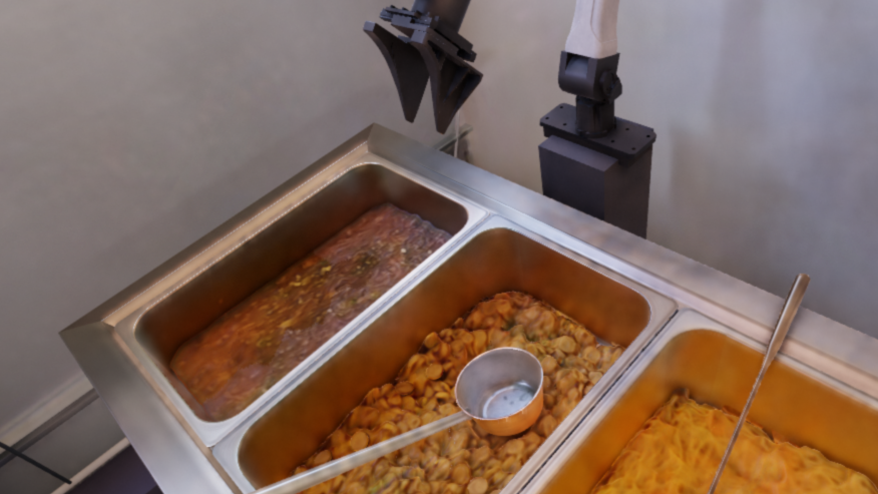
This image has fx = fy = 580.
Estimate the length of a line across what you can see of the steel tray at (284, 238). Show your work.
Actual size: about 53.2 cm
Edge pixels: (160, 388), (416, 174)
Size in pixels = sqrt((416 - 160)^2 + (388 - 174)^2) = 334 px
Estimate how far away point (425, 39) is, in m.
0.583
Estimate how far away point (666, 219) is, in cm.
139.5
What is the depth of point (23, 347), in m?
1.147
